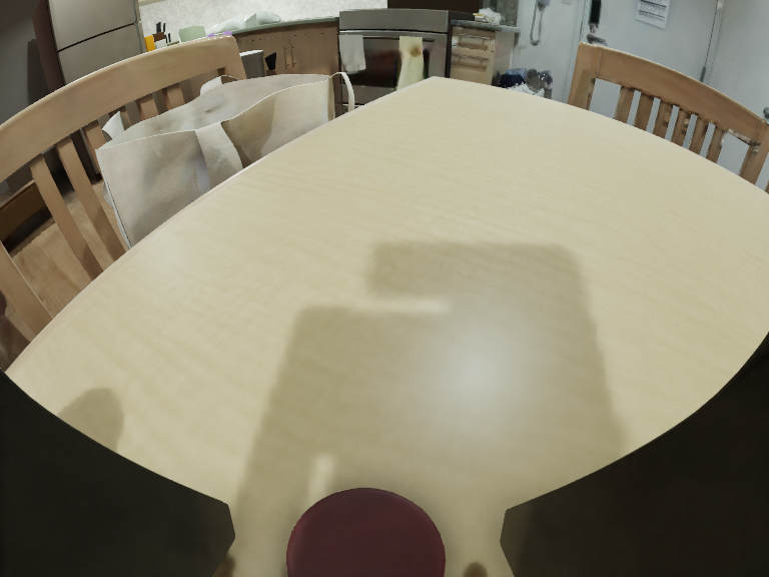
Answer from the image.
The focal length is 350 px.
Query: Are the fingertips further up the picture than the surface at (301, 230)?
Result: Nope.
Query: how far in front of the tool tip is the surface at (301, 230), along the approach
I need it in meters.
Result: 0.112 m.
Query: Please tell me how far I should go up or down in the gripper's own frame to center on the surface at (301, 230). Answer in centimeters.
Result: 8.8 cm up.
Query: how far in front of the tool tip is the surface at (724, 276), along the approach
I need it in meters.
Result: 0.088 m.
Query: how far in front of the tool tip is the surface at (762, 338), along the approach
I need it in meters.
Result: 0.050 m.
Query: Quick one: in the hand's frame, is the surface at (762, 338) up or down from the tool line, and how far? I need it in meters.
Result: 0.028 m up.
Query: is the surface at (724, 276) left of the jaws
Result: Nope.
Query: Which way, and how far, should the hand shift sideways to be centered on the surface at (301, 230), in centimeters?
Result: 3.9 cm left.
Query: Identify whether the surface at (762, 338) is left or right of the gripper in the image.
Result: Right.
